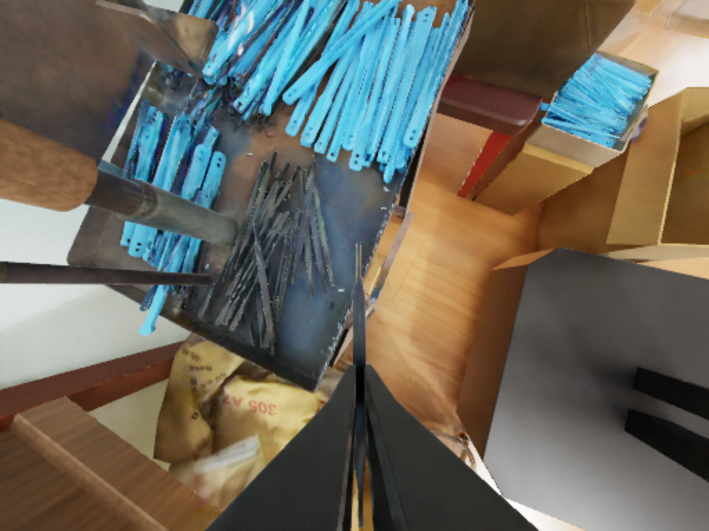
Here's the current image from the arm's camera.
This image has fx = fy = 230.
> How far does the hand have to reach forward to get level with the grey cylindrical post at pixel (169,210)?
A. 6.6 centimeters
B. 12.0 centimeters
A.
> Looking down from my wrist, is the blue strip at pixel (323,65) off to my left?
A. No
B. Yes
B.
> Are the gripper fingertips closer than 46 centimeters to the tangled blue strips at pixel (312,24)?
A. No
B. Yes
B.
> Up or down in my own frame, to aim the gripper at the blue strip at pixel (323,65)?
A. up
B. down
A.
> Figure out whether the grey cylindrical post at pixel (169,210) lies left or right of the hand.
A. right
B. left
B.
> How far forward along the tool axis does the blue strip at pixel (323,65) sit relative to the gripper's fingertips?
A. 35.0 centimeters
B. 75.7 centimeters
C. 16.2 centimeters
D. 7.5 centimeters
C.
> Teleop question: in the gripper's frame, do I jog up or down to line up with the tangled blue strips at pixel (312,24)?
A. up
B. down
A.
